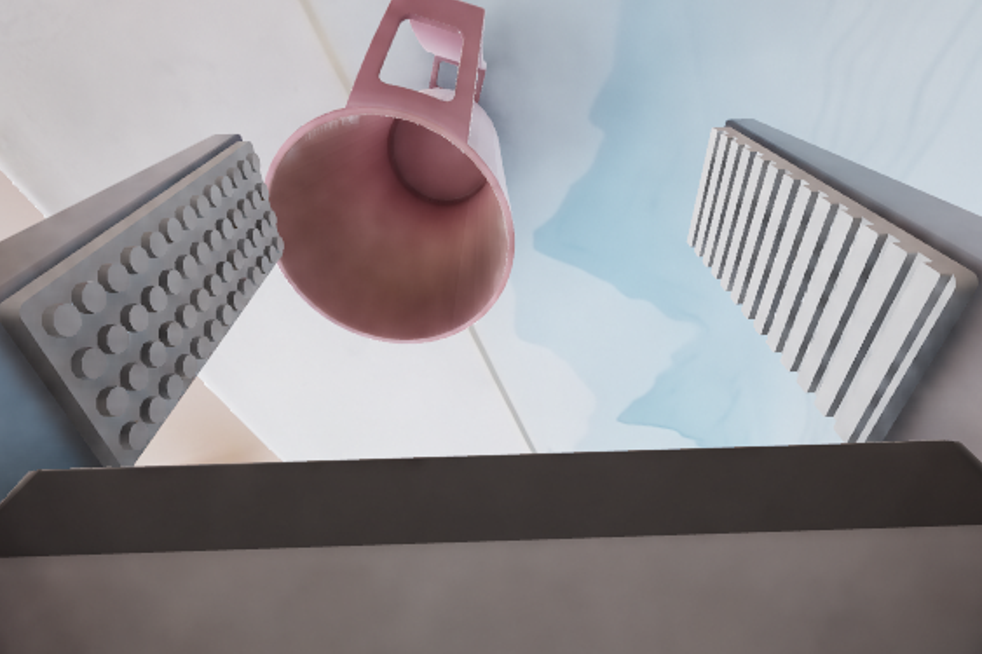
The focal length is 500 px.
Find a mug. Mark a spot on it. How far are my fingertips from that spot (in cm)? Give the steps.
Where the fingertips would meet: pixel (485, 173), depth ~ 10.2 cm
Mug: pixel (403, 227), depth ~ 21.9 cm
Forward = object depth - fingertip depth = 21.9 - 10.2 = 11.7 cm
Right of the fingertips ~ -3.7 cm
Down from the fingertips ~ -1.2 cm
Straight-line distance = sqrt(forward**2 + right**2 + down**2) = sqrt(11.7**2 + (-3.7)**2 + (-1.2)**2) = 12.3 cm
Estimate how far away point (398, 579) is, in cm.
2.2
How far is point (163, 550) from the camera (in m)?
0.023
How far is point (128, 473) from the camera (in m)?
0.027
